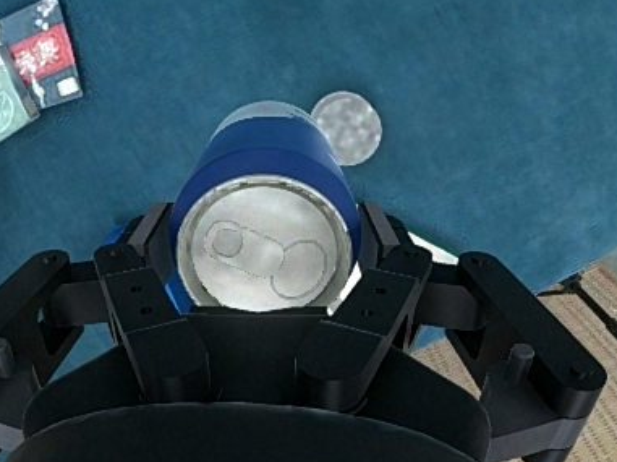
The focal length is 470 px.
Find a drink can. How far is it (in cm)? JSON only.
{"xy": [253, 239], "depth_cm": 14.0}
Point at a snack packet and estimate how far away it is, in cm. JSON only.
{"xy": [34, 41], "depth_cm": 37.5}
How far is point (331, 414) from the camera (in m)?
0.041
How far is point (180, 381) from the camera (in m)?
0.067
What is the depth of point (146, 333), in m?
0.077
